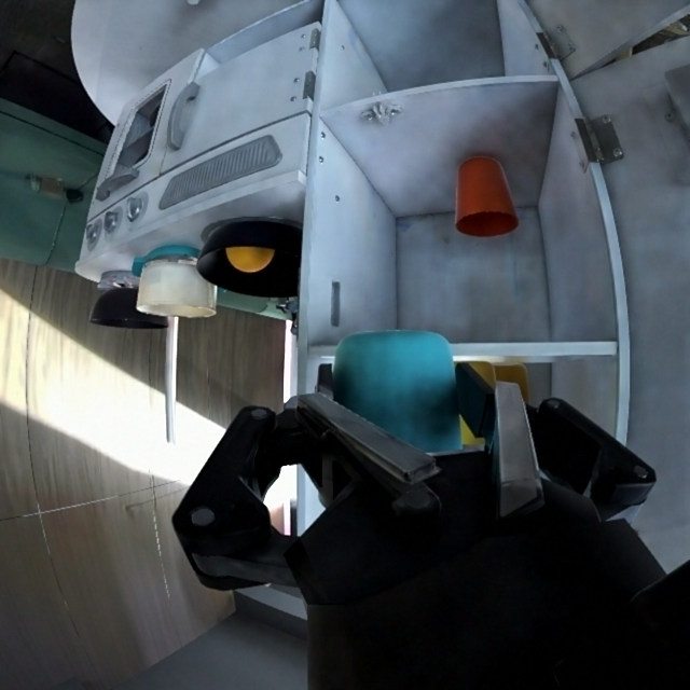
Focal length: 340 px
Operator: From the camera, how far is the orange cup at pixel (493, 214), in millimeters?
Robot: 387 millimeters
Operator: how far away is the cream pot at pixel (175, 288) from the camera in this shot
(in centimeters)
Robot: 41.6 centimeters
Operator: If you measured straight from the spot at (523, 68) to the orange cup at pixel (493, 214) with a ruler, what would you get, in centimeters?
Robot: 22.2 centimeters
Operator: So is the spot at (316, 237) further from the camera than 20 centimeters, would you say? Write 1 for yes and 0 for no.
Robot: 1
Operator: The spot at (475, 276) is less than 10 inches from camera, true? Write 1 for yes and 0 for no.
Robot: 0
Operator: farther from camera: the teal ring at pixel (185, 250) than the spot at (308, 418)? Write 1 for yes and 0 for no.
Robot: 1
